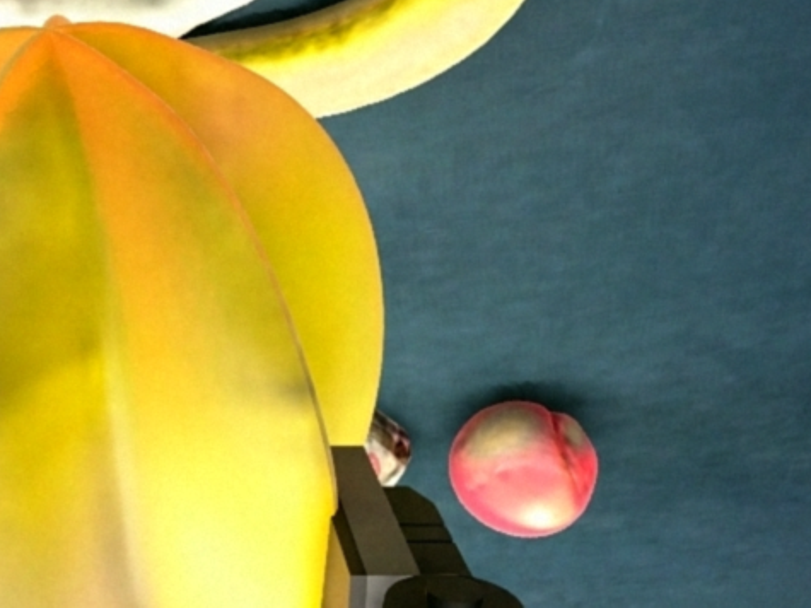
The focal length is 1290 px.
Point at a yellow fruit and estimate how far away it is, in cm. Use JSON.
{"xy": [144, 374], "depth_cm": 13.3}
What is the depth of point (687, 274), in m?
0.598
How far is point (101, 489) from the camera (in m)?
0.138
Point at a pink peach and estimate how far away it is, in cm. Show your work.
Position in the image: (538, 489)
Opposite edges: (452, 445), (592, 492)
Size in pixels = sqrt((592 - 452)^2 + (492 - 445)^2) = 148 px
Physical size ≈ 7.2 cm
Depth = focal length * physical size / size in pixels = 1290 * 7.2 / 148 = 62.8 cm
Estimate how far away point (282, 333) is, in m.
0.123
